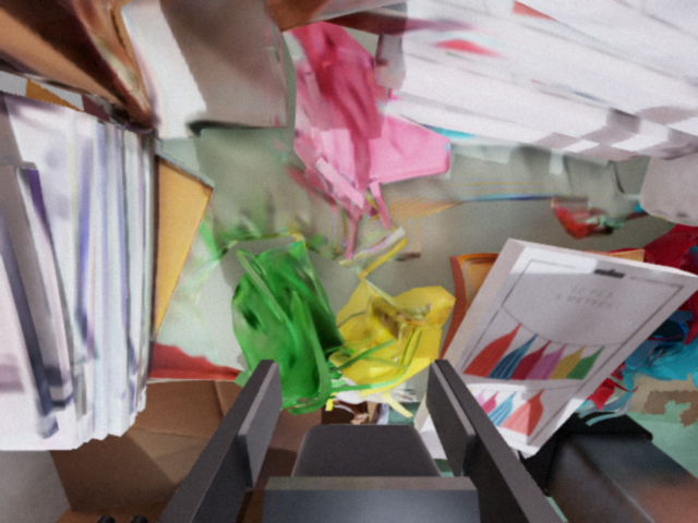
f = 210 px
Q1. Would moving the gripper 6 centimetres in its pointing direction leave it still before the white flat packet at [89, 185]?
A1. yes

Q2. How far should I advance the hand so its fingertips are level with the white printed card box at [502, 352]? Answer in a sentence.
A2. The forward distance from the fingertips along the gripper's axis to the white printed card box at [502, 352] is 9.2 centimetres.

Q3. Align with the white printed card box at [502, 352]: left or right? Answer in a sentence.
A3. The white printed card box at [502, 352] is positioned to the gripper's right.

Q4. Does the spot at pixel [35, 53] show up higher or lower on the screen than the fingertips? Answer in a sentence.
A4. The spot at pixel [35, 53] is higher in the frame.

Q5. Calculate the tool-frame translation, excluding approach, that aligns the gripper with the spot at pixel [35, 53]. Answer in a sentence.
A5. Aligning the claw with the spot at pixel [35, 53] in gripper coordinates takes 22.1 centimetres left and 19.5 centimetres up.

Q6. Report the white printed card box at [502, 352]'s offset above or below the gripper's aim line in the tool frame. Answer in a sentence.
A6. In gripper coordinates, the vertical correction needed to align with the white printed card box at [502, 352] is 5.0 centimetres down.

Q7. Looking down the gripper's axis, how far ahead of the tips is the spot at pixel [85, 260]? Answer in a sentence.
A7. Moving straight along its axis, the tool tip reaches the level of the spot at pixel [85, 260] after 9.3 centimetres.

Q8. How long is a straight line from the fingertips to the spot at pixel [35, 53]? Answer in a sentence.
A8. From the fingertips, the distance to the spot at pixel [35, 53] comes to 30.6 centimetres.

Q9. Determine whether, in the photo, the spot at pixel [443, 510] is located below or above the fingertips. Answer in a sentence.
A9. The spot at pixel [443, 510] appears below the fingertips in the photo.

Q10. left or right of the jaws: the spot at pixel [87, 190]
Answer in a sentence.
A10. Horizontally, the spot at pixel [87, 190] is offset from the gripper to the left.

